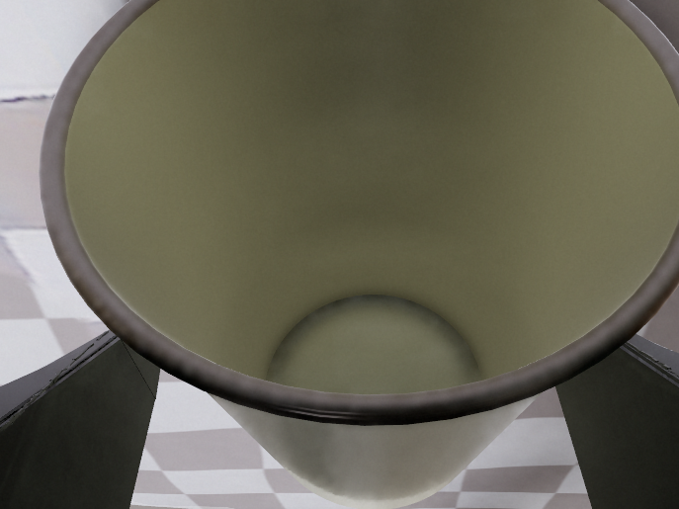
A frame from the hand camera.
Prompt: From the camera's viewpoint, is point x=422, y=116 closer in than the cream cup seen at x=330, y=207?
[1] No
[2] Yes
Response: 2

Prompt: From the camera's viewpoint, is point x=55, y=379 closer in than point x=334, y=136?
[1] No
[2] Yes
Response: 2

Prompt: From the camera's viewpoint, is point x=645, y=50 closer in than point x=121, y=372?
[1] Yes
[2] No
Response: 1

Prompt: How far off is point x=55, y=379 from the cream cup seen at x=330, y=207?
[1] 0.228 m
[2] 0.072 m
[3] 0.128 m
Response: 2

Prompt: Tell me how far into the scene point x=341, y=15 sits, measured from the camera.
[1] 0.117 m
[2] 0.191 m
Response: 1

